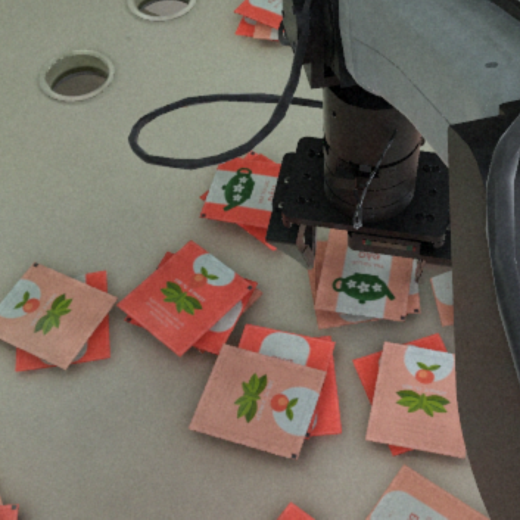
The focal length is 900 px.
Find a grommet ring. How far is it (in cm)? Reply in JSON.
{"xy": [84, 64], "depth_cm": 82.2}
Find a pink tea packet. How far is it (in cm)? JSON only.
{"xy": [61, 327], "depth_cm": 63.2}
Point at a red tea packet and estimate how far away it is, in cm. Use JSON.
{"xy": [99, 343], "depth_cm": 63.3}
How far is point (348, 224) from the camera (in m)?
0.55
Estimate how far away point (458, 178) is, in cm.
23.5
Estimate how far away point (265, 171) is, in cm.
71.0
